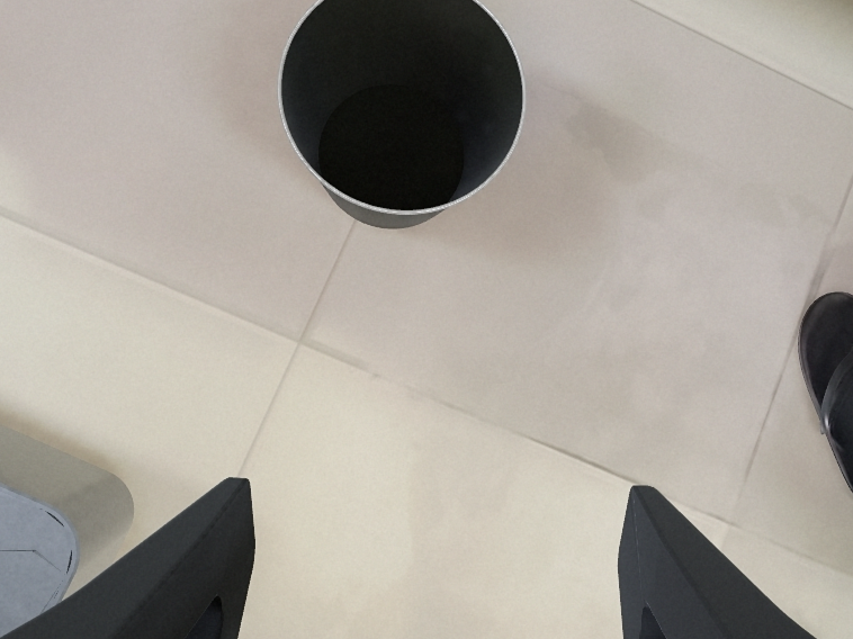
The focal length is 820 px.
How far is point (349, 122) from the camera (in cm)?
106.4
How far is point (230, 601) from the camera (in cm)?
10.1
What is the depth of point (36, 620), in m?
0.071
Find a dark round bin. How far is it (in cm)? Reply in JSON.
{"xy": [398, 134], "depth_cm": 107.2}
